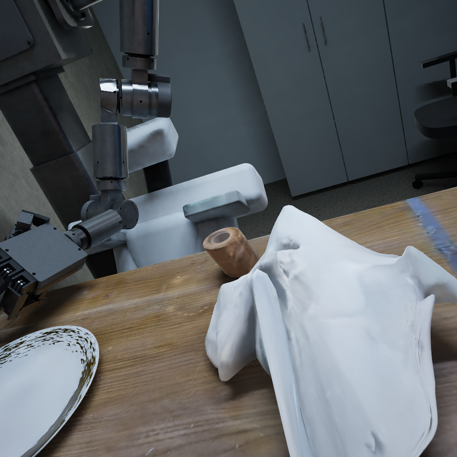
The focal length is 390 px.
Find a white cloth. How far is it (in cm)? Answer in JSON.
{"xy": [342, 397], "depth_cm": 28.0}
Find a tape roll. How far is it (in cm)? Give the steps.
Location: (235, 252)
Endpoints: (217, 264), (247, 238)
Size in the image = √((247 − 217)² + (264 − 238)²) = 40 px
Real size ≈ 5.6 cm
Distance = focal length × real size / size in the image = 390 × 5.6 / 40 = 54.6 cm
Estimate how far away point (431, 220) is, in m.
0.519
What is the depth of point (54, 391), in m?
0.469
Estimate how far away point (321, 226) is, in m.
0.434
